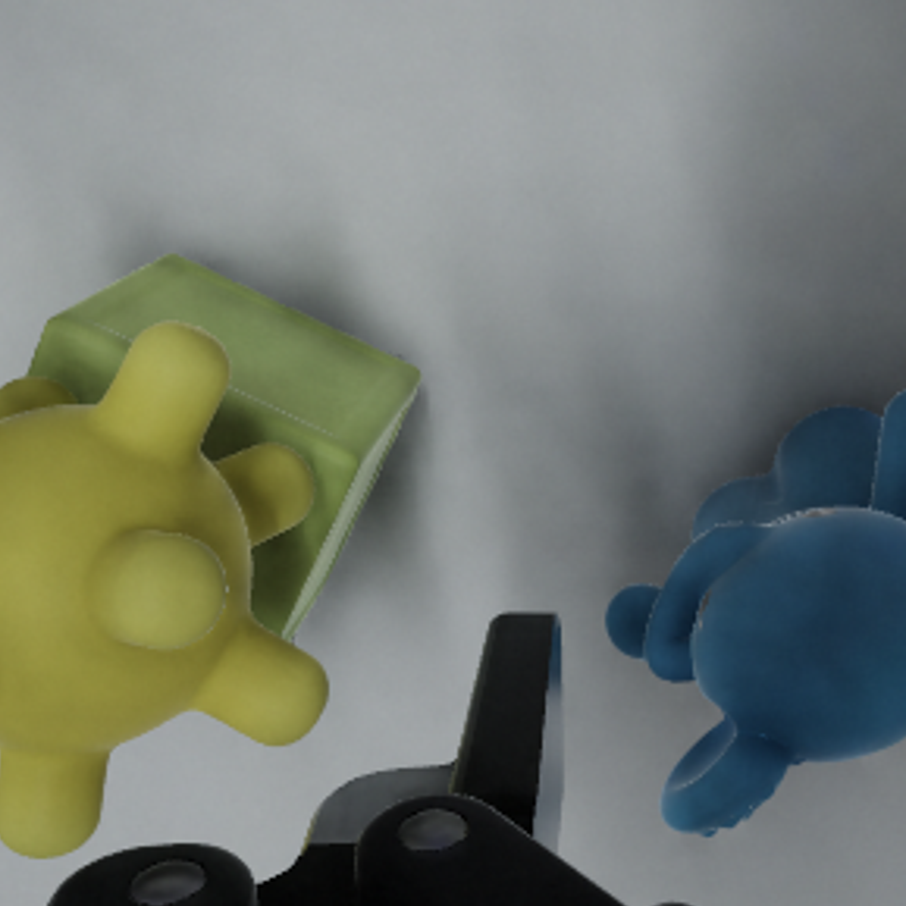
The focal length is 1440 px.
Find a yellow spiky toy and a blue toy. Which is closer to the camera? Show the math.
Yellow spiky toy: at (48, 584), depth ≈ 18.1 cm
Blue toy: at (873, 647), depth ≈ 20.3 cm
Comparison: 18.1 < 20.3
Closer to the camera: yellow spiky toy
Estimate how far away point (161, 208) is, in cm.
27.7
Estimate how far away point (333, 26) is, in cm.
26.5
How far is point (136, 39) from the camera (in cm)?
26.8
